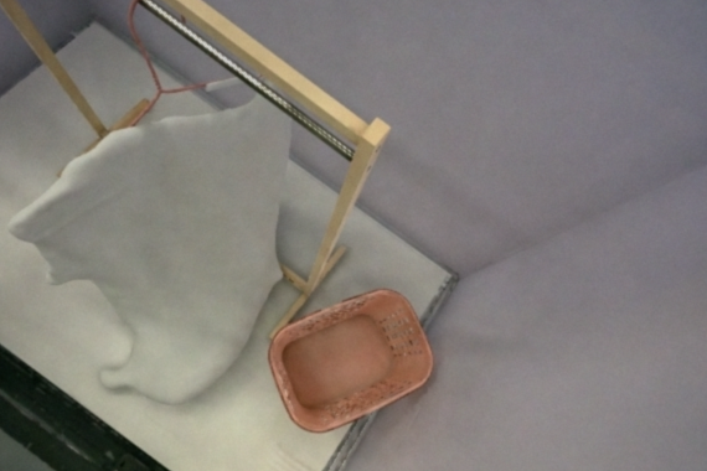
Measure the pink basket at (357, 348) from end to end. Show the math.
Actual span ≈ 29.6 cm
Endpoints: (278, 391), (422, 327)
Span in the image = √((422 − 278)² + (391 − 327)²) = 158 px
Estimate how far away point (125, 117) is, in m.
0.875
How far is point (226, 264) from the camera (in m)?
0.715
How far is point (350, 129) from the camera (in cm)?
28.0
